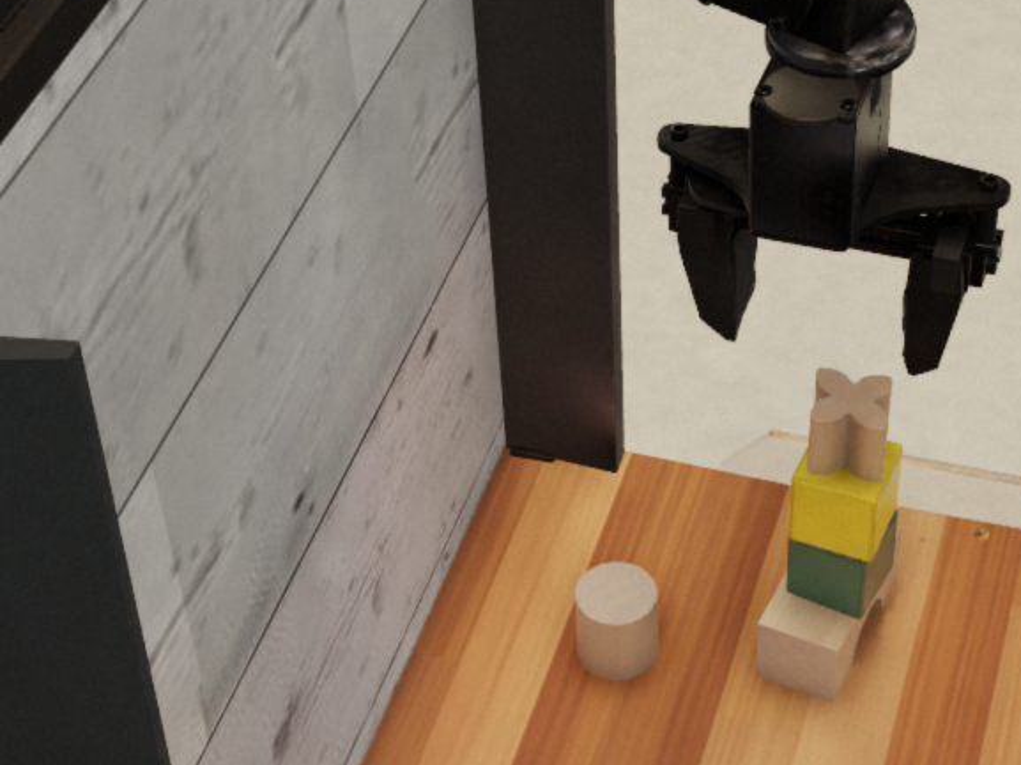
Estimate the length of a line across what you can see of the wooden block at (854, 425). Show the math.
Real size ≈ 2.4 cm
Endpoints: (810, 421), (888, 429)
Size in pixels = √((888 - 810)² + (429 - 421)²) = 78 px
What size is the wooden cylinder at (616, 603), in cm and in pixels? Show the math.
Real size ≈ 4.1 cm
Endpoints: (616, 561), (616, 680)
Size in pixels = 680 - 561 = 119 px
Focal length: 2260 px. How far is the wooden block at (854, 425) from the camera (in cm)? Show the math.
Distance = focal length · real size / size in pixels = 2260 · 2.4 / 78 = 69.5 cm
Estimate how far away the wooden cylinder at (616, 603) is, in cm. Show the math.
Distance = focal length · real size / size in pixels = 2260 · 4.1 / 119 = 77.9 cm
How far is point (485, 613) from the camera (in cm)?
80.2
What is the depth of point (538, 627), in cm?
79.6
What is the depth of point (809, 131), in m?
0.59
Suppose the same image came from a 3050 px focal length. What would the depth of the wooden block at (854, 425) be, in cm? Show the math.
Distance = focal length · real size / size in pixels = 3050 · 2.4 / 78 = 93.8 cm
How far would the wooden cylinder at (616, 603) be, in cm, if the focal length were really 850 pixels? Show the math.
Distance = focal length · real size / size in pixels = 850 · 4.1 / 119 = 29.3 cm
